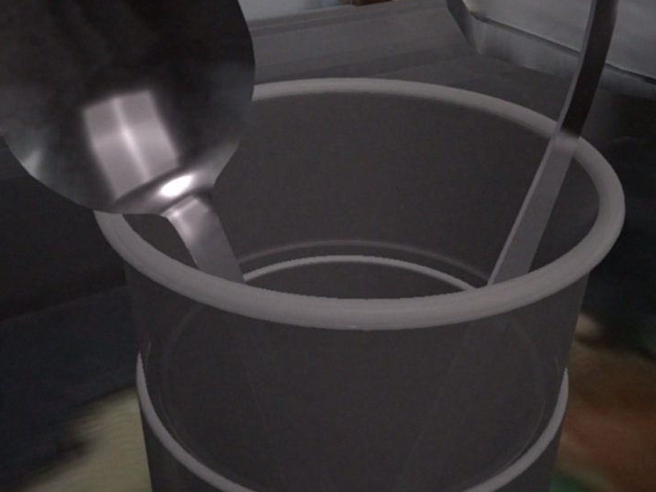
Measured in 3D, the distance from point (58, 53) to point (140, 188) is 20 mm.
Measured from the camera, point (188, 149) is 102 mm away.
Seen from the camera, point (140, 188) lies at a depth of 100 mm.
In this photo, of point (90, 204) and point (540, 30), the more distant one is point (540, 30).
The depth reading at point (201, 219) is 102 mm.
